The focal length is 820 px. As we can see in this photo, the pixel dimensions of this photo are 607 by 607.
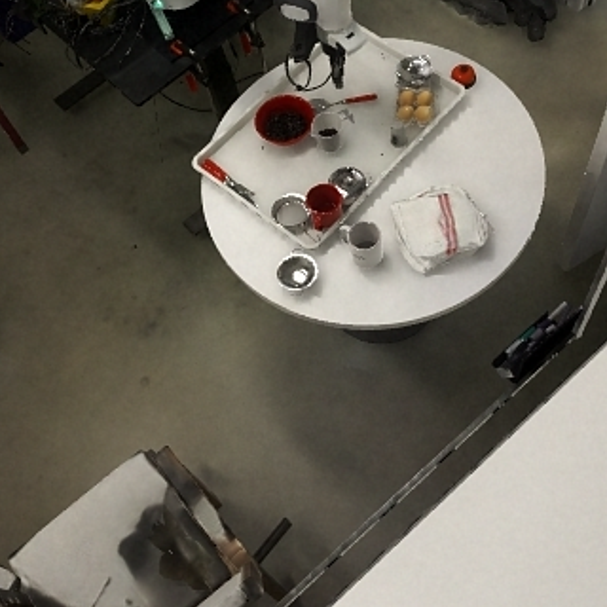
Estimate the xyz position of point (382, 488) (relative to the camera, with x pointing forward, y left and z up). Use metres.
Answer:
(2.514, -0.244, -0.573)

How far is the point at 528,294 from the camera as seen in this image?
8.954 ft

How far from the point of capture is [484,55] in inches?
125.57

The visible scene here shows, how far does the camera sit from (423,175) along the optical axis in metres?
2.132

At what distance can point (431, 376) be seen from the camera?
264.9 cm

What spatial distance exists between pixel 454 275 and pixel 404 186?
291 mm

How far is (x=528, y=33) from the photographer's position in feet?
10.395

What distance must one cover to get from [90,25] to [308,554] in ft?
5.436

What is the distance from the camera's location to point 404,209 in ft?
6.597

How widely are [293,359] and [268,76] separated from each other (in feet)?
3.040

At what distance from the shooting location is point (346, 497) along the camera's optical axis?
2.516 metres

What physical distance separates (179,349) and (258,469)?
51.1cm

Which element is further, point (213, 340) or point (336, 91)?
point (213, 340)

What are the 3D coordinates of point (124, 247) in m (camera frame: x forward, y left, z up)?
(3.014, 0.653, 0.204)

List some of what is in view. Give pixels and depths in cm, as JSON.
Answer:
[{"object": "red bowl", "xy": [291, 105], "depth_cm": 224.3}, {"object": "white folded towel", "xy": [425, 264], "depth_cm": 197.8}, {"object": "red mug", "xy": [323, 209], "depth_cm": 211.7}]

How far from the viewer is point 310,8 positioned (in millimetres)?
1874

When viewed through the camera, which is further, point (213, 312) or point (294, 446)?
point (213, 312)

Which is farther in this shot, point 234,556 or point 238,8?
point 238,8
